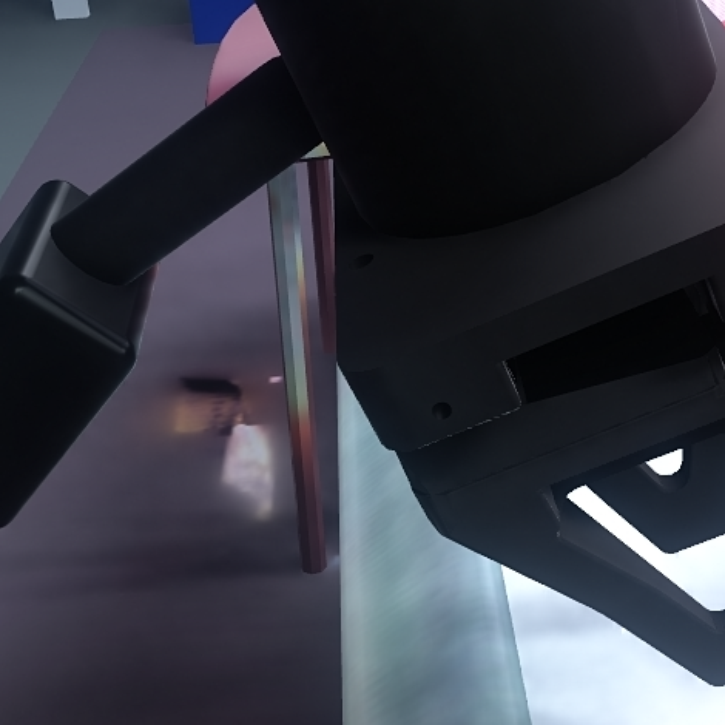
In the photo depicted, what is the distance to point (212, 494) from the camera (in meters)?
1.80

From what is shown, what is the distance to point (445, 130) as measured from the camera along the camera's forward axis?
0.566ft

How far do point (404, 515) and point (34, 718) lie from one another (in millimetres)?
1158

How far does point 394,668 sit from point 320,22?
0.20 meters

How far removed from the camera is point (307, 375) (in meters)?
1.51

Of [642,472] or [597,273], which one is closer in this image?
[597,273]

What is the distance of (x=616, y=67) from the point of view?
0.17m

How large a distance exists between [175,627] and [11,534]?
31.9 centimetres

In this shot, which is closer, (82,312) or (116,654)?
(82,312)

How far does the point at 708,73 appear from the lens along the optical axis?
18.4 centimetres

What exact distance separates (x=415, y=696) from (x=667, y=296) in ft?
0.53

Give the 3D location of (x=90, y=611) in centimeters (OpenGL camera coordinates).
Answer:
(-32.3, -29.6, -159.0)

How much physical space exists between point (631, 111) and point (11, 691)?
142.2 cm

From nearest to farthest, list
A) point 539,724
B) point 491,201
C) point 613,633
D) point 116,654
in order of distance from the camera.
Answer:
point 491,201, point 539,724, point 613,633, point 116,654

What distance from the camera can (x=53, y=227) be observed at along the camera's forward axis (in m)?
0.21

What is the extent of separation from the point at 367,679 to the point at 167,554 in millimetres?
1374

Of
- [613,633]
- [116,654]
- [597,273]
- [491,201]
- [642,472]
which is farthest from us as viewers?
[116,654]

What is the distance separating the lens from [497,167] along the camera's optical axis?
0.17m

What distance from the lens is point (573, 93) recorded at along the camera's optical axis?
169 millimetres

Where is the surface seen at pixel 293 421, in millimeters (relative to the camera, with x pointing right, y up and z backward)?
(-78, -68, -1532)

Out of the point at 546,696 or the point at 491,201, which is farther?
the point at 546,696

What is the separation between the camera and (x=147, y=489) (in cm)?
181.8

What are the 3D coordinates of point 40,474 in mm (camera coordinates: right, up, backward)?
(-49, -17, -205)
